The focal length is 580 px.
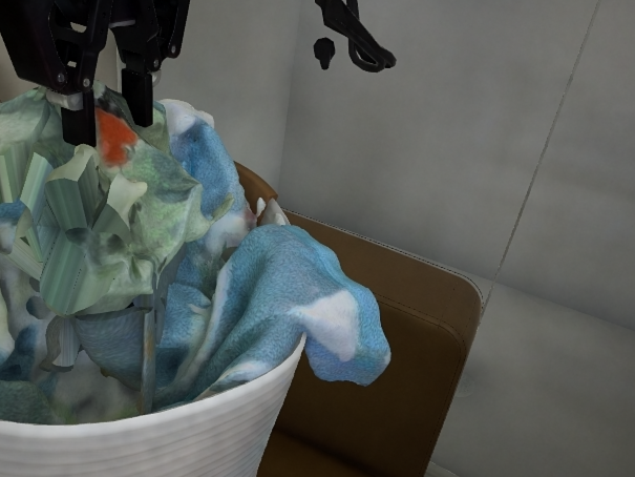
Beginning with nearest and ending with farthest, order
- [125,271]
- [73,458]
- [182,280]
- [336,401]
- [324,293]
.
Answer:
1. [73,458]
2. [125,271]
3. [324,293]
4. [182,280]
5. [336,401]

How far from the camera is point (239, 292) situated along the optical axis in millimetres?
425

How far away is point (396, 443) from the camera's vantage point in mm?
666

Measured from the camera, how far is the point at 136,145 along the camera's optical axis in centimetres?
37.2

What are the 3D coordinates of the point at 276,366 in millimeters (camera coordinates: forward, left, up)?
(329, 23, -72)

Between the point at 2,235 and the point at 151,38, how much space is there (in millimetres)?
200

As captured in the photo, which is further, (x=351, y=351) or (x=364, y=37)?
(x=351, y=351)

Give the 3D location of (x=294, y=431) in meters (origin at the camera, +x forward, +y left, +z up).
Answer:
(0.731, 0.029, -0.242)

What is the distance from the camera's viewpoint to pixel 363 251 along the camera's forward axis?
650 mm

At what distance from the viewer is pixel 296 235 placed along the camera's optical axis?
1.374 ft

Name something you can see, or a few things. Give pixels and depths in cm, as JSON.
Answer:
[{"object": "blue grey cloth", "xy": [102, 336], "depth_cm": 33.8}, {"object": "pale green cloth", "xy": [96, 252], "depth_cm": 34.4}]

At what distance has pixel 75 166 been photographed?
299 mm

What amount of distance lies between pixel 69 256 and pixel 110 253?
0.024m

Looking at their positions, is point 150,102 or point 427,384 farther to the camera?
point 427,384

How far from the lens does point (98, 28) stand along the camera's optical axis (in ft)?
1.031

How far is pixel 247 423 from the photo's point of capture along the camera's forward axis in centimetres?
33.4

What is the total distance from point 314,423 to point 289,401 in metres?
0.040

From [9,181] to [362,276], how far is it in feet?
1.198
